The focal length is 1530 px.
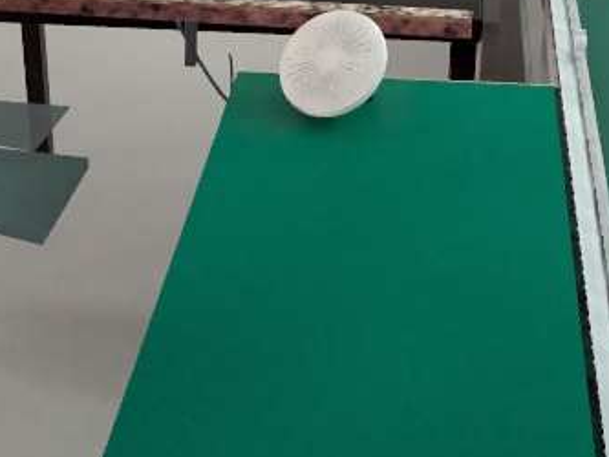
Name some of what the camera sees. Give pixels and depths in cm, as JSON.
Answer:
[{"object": "fan", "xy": [346, 74], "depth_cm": 185.1}]

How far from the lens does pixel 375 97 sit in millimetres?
1951

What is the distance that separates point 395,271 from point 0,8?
958 millimetres

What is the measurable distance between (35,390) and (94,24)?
69.9cm

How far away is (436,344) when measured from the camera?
4.783ft

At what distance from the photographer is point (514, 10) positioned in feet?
8.221

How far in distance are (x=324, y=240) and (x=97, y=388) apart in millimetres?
1121

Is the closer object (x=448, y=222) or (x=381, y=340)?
(x=381, y=340)

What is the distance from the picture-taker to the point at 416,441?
1.327 m

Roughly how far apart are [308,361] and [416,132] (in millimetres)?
510

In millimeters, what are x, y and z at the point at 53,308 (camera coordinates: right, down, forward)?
(-470, 149, 2876)

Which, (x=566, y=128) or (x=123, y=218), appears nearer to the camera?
(x=566, y=128)

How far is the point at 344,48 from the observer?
1.867 meters

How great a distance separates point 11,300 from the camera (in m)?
2.898

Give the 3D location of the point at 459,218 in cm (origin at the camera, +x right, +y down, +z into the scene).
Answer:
(17.0, -1.1, 167.4)

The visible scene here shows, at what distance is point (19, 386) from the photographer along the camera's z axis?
2.656 meters

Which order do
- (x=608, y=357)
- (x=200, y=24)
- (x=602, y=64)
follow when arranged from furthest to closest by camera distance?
(x=200, y=24) → (x=602, y=64) → (x=608, y=357)

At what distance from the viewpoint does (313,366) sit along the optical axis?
142.5 centimetres
